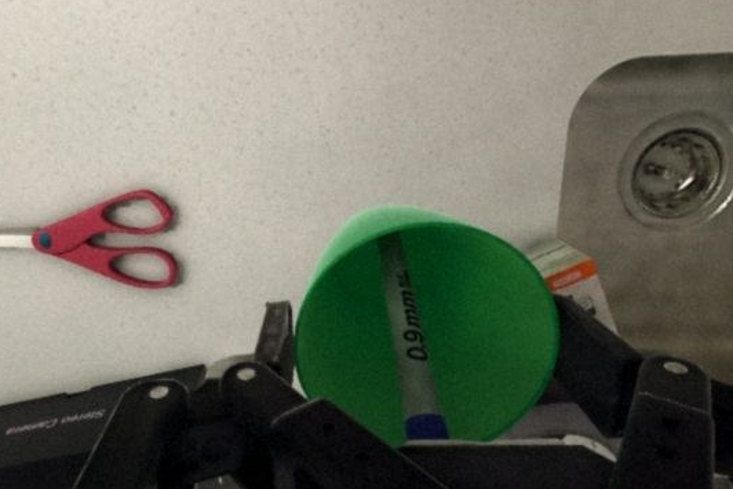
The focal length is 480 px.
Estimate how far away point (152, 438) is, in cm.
9.0
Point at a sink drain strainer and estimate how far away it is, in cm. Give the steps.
Location: (677, 160)
Endpoints: (634, 174), (717, 174)
Size in the image = 717 - 634 = 83 px
Real size: about 8.0 cm
Distance = focal length * real size / size in the image = 480 * 8.0 / 83 = 46.3 cm
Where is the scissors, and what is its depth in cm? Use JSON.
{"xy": [69, 236], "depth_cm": 32.5}
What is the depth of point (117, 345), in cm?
35.8
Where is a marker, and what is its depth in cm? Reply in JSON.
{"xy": [412, 356], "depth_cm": 15.9}
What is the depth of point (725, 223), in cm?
47.7
